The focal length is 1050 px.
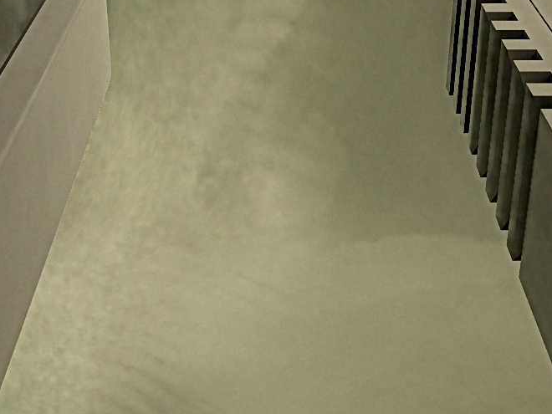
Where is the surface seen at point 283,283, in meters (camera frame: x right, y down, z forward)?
(0.001, 0.013, 0.175)

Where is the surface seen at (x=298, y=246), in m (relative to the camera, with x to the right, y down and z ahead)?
(0.004, 0.006, 0.172)

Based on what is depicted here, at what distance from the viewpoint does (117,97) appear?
0.170 meters

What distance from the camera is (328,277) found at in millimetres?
175

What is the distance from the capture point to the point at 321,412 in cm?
18.7

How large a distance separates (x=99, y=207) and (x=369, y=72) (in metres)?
0.051

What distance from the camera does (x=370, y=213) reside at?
0.169 m

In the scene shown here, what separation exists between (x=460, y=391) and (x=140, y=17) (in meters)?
0.084

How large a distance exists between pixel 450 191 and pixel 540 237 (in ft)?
0.338

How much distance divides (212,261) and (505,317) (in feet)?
0.163

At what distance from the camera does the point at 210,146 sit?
0.546 ft

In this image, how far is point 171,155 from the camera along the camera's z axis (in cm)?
16.9

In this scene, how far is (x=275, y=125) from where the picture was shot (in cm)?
16.2

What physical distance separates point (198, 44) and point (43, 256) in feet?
0.311

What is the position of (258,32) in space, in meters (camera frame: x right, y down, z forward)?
(-0.003, -0.026, 0.155)

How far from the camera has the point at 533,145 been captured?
0.067 m

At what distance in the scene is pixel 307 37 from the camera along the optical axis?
0.505 feet

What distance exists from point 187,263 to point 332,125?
35 mm
